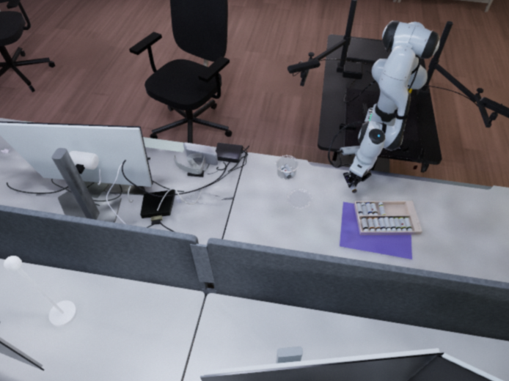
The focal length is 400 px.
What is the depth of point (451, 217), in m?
1.929
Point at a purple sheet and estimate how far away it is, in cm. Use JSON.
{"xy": [348, 231], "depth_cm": 186.1}
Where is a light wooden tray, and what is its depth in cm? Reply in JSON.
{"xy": [392, 209], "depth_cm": 194.0}
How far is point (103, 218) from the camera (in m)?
1.851
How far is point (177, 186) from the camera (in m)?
1.996
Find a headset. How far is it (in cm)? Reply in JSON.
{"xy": [191, 151], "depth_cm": 203.9}
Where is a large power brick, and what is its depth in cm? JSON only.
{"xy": [229, 154], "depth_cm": 209.8}
